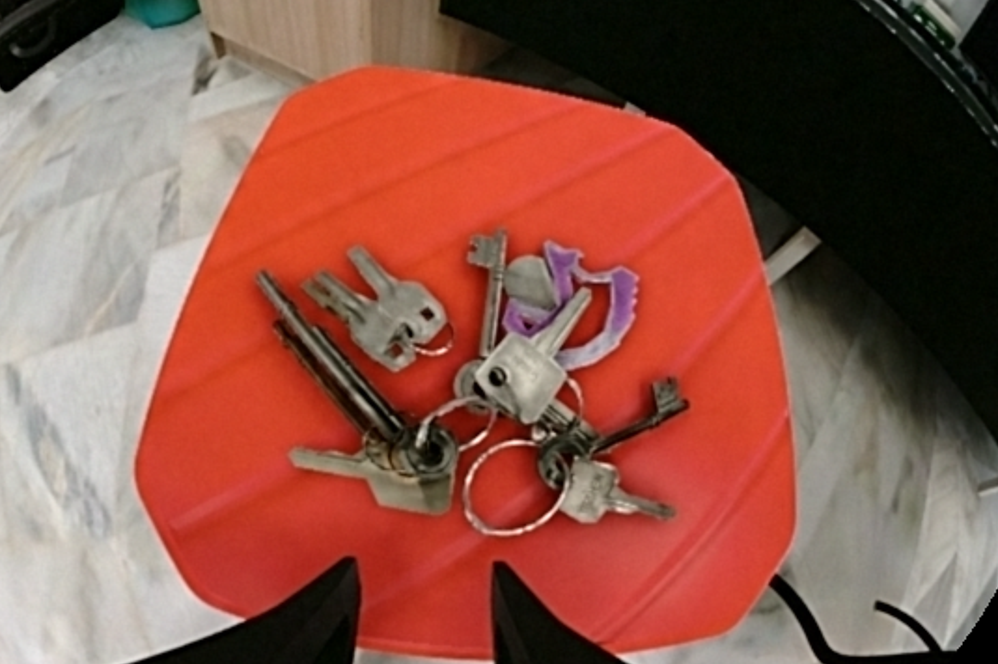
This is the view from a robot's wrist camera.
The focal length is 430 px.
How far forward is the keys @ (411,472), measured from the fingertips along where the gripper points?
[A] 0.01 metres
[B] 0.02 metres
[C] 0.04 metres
[C] 0.04 metres
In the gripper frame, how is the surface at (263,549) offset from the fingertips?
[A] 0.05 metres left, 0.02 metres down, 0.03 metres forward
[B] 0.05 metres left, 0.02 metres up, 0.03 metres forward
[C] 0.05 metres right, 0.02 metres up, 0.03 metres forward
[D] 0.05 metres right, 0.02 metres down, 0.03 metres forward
[A] 0.05 metres left, 0.02 metres down, 0.03 metres forward
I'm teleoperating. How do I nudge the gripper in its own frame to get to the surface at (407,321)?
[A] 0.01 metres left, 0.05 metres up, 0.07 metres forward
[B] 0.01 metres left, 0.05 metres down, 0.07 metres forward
[A] 0.01 metres left, 0.05 metres up, 0.07 metres forward
